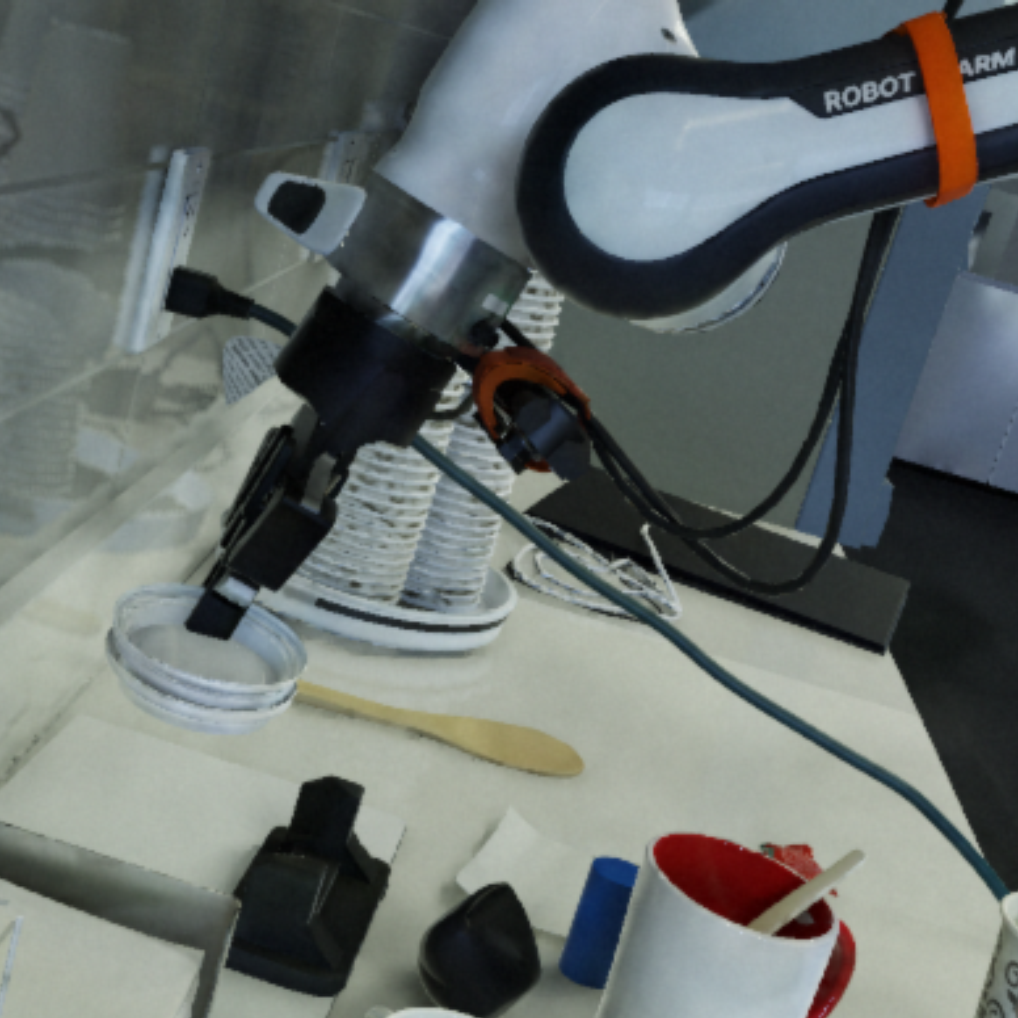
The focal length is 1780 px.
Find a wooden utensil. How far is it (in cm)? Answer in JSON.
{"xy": [478, 735], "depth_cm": 115.4}
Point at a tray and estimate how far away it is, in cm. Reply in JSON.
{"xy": [363, 617], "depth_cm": 125.9}
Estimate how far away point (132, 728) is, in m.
1.033
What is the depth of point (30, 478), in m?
0.886
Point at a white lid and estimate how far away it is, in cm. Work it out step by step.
Pixel: (200, 683)
Opposite edges: (108, 629), (295, 692)
Span in pixels = √((295 - 108)² + (692 - 629)²) = 197 px
Actual span ≈ 9.5 cm
Distance = focal length · actual span / span in pixels = 1780 · 9.5 / 197 = 85.8 cm
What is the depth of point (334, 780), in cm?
89.2
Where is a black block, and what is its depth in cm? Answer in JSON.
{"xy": [295, 888], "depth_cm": 79.1}
